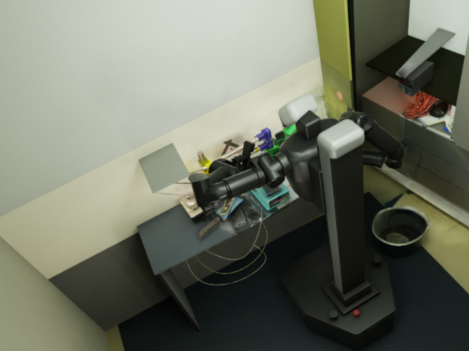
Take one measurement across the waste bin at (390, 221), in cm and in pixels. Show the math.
True span ≈ 36.0 cm
Edge pixels: (386, 254), (410, 205)
Span in pixels = √((410 − 386)² + (254 − 205)²) = 55 px
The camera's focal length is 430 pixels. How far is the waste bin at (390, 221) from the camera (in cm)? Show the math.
Depth = focal length × true span / span in pixels = 430 × 36.0 / 55 = 281.5 cm
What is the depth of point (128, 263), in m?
2.732
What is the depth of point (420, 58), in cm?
252.2
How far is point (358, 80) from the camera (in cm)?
326.1
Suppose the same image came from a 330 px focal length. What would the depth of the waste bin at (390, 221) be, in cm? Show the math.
Depth = focal length × true span / span in pixels = 330 × 36.0 / 55 = 216.0 cm
